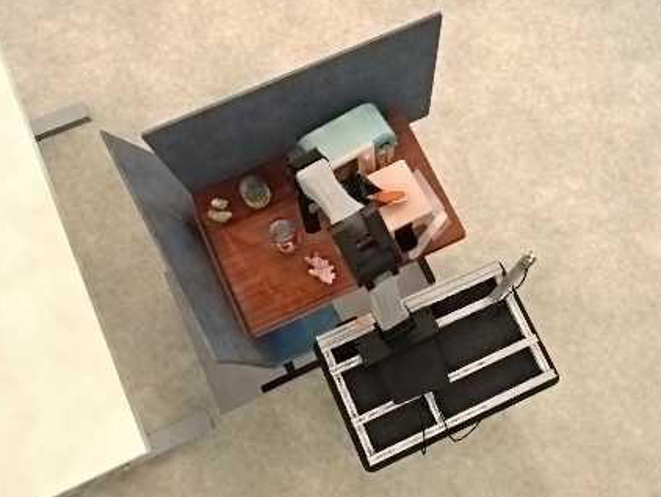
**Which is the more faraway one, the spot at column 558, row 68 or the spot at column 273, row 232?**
spot at column 558, row 68

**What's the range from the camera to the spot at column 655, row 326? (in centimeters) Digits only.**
185

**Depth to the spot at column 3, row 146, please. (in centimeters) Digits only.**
148

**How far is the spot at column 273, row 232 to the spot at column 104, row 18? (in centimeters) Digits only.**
165

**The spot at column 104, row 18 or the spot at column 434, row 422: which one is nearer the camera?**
spot at column 434, row 422

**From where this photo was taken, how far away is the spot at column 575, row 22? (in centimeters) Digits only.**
227

